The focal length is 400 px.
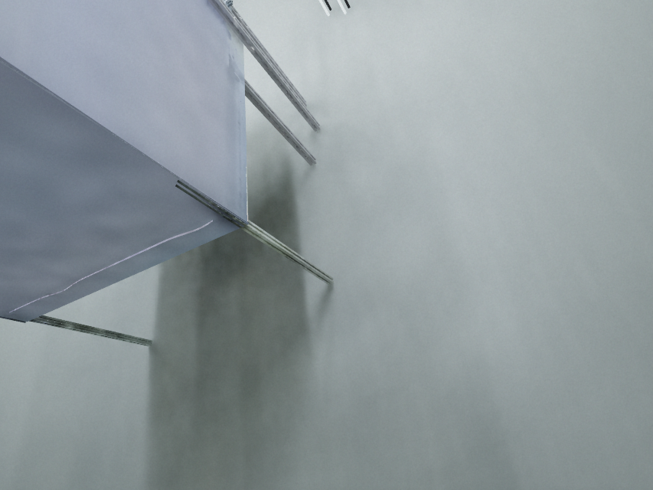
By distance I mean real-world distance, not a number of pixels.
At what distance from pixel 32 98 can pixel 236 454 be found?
5.199 ft

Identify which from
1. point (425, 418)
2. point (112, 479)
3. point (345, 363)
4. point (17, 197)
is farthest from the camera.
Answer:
point (112, 479)

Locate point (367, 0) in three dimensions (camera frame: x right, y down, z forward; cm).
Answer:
(28.6, -167.6, 270.2)

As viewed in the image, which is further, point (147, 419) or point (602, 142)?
point (147, 419)

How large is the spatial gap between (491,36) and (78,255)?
217.5 centimetres

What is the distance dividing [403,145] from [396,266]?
0.679 m

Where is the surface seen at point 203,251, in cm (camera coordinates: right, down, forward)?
(-75.7, 4.0, 249.1)

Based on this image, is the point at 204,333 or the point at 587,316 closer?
the point at 587,316

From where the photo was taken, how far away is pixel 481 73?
199.0 centimetres

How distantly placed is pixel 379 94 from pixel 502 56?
2.214ft

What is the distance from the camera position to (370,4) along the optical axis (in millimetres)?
2669

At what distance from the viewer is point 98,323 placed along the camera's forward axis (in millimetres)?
2716

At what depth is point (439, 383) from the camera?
150.7cm

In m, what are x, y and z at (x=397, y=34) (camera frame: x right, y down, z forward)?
(0.441, -1.299, 2.418)

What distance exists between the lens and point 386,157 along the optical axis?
207.6 cm

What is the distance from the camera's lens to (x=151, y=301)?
8.343ft

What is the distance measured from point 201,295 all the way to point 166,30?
1418 mm

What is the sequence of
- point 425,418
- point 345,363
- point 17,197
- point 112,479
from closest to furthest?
point 17,197
point 425,418
point 345,363
point 112,479

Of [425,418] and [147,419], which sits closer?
[425,418]

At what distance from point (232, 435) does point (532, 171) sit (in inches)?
70.88

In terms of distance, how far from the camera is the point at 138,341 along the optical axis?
230.7cm

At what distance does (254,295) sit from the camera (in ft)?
7.041

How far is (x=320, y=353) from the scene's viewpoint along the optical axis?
1.813m
